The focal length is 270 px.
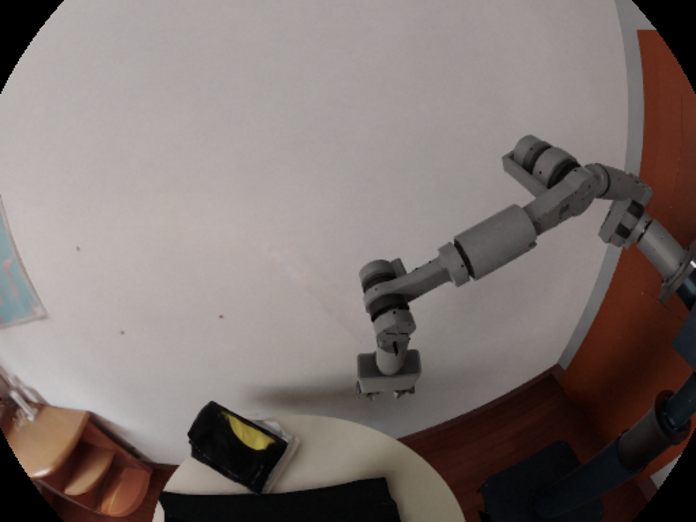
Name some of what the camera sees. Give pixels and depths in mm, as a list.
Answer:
- folded black garment [257,484]: 460 mm

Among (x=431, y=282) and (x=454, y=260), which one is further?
(x=431, y=282)

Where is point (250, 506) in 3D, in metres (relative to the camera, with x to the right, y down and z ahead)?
(-0.240, 0.605, 0.425)

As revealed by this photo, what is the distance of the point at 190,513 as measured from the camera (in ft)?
1.22

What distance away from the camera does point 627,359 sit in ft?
2.48

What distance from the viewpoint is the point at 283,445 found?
0.56 meters

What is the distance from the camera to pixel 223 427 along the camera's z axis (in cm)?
55.4

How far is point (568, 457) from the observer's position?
26.93 inches

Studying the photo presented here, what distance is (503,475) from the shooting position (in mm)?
741

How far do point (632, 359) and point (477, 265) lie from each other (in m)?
1.48

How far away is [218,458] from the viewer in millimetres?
481

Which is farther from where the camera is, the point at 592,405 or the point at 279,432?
the point at 592,405

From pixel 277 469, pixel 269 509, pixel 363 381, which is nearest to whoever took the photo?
pixel 363 381

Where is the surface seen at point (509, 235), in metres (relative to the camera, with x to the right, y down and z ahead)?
(0.169, -0.026, 0.244)

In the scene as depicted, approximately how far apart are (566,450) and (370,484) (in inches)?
42.21

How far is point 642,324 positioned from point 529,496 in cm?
95.6

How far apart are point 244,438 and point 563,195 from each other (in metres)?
0.80

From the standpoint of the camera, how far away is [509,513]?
1.888ft
